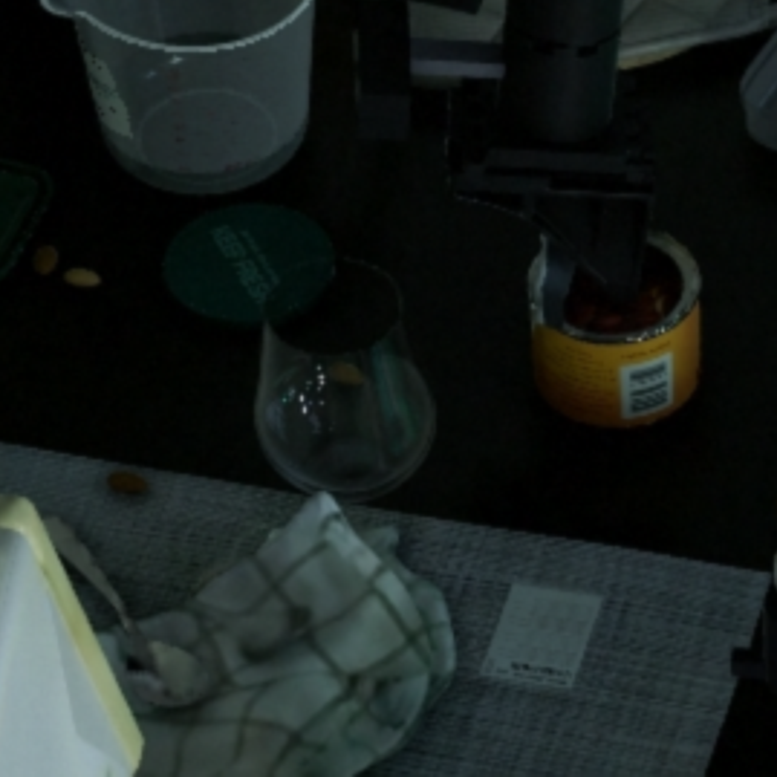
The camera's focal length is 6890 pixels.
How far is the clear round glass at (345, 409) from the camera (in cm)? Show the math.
Real size ≈ 11.9 cm
Endpoints: (345, 257), (345, 502)
Size in the image = 502 - 257 = 245 px
Distance from the camera = focal length × real size / size in the image = 6890 × 11.9 / 245 = 334.7 cm
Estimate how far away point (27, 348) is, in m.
3.47
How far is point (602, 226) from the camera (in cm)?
336.9
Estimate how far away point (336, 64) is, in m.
3.62
